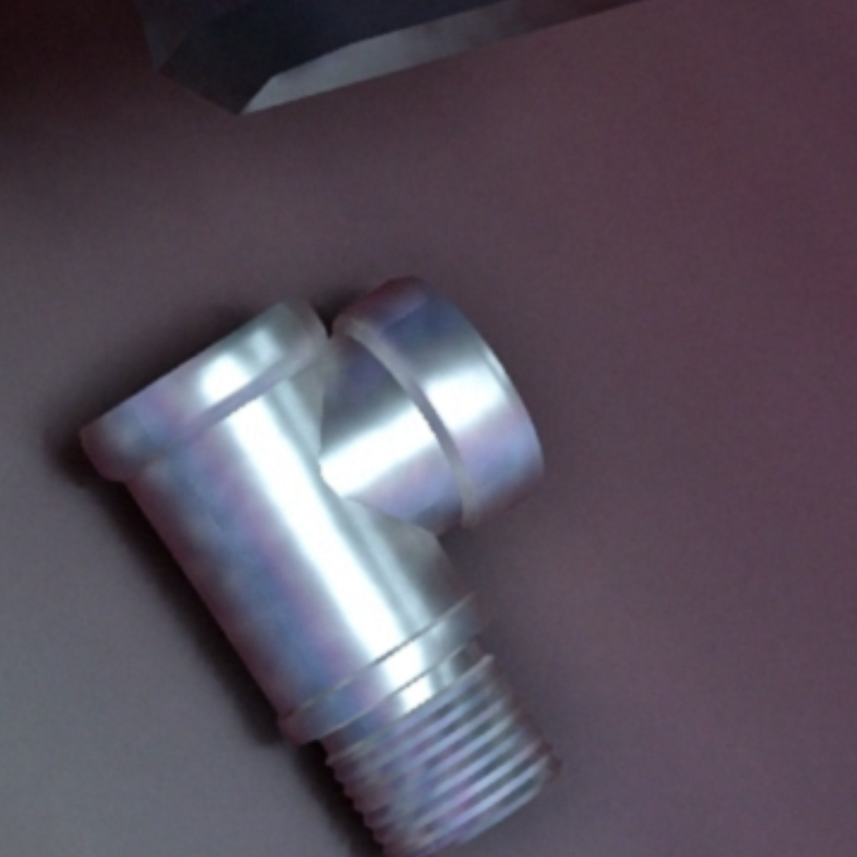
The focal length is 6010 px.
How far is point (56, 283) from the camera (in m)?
0.594
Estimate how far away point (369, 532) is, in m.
0.573
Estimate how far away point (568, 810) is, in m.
0.596
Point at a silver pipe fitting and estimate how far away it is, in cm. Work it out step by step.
Location: (333, 446)
Opposite edges: (237, 329), (555, 779)
Size in pixels = √((555 − 237)² + (779 − 329)²) = 551 px
Physical size ≈ 5.3 cm
Depth = focal length × physical size / size in pixels = 6010 × 5.3 / 551 = 57.8 cm
